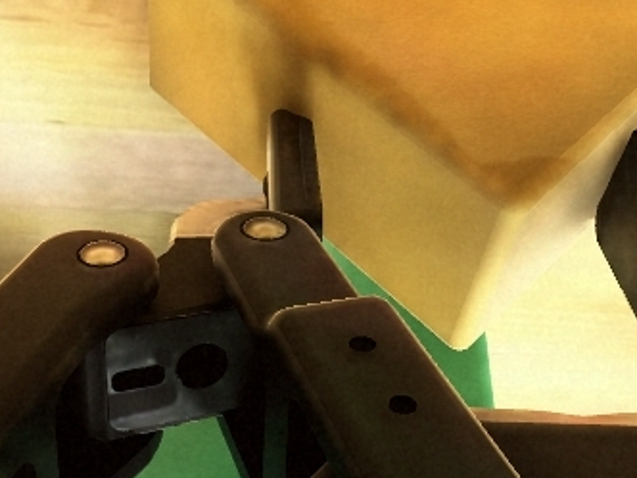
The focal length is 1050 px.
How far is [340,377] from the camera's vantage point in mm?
89

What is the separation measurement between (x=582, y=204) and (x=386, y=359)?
0.255 ft

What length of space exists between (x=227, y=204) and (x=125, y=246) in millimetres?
23

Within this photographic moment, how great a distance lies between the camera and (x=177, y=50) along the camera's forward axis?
17.1 centimetres

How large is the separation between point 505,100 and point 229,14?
43mm

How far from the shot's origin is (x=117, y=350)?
0.371ft

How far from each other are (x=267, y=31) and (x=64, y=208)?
84mm

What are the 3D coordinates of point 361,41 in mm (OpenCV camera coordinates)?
(6, -28, 146)

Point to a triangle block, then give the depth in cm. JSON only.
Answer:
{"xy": [490, 133], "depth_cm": 13.8}

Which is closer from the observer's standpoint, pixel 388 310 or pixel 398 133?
pixel 388 310

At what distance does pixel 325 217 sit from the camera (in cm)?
16.6

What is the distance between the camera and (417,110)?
0.458 feet

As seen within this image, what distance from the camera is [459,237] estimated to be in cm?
14.3

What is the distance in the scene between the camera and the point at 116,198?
213 mm

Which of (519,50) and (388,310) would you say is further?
(519,50)

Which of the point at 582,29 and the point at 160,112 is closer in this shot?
the point at 582,29

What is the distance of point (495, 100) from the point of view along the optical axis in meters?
0.142

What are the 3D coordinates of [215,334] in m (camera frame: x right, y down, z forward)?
(-0.011, 0.011, 0.117)
